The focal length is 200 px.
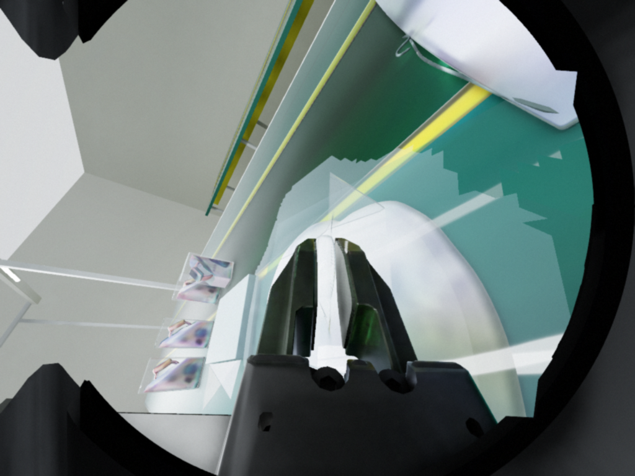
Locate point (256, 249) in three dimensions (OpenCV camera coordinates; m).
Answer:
(-0.150, 0.028, 0.499)

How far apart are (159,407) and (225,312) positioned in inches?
43.77

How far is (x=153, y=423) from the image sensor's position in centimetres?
3.1

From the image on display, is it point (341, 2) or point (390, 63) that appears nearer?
point (390, 63)

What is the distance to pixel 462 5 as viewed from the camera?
0.180 m

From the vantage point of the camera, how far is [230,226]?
88.4cm

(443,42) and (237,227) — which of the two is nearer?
(443,42)

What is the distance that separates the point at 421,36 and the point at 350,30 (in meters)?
0.278

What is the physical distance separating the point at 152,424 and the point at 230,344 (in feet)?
1.212

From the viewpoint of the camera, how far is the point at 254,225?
22.88 inches

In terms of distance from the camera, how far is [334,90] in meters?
0.390

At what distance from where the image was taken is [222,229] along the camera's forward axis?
1.087 meters

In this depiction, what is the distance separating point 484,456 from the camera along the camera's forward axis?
11mm

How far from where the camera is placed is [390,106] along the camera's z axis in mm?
237

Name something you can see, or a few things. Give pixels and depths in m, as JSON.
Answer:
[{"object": "white box", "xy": [220, 351], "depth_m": 0.380}, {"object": "thin wire", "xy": [436, 65], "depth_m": 0.189}]

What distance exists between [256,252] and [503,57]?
0.474 metres

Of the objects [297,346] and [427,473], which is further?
[297,346]

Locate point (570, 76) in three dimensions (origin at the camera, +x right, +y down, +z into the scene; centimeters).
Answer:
(13.2, -8.4, 10.6)
